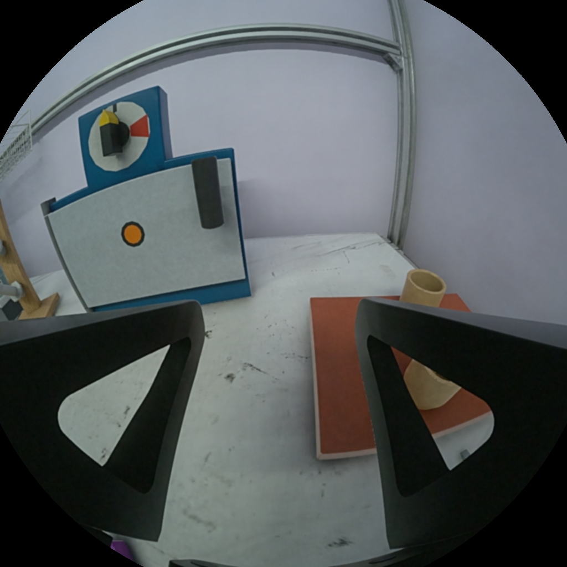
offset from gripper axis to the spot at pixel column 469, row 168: right 255 millimeters, up 112 millimeters
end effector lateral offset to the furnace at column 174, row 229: left 91 millimeters
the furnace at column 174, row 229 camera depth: 167 millimeters
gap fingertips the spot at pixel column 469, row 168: 327 millimeters
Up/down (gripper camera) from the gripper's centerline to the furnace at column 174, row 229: up
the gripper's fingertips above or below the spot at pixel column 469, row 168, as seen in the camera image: below
